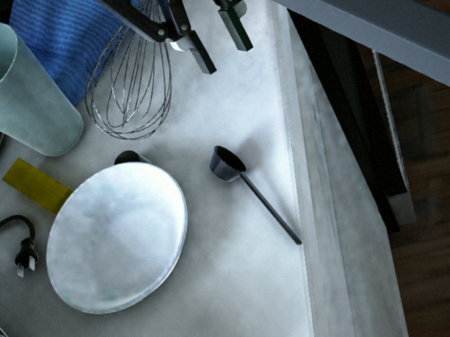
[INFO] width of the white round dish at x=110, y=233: 138 mm
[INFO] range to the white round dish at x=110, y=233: 602 mm
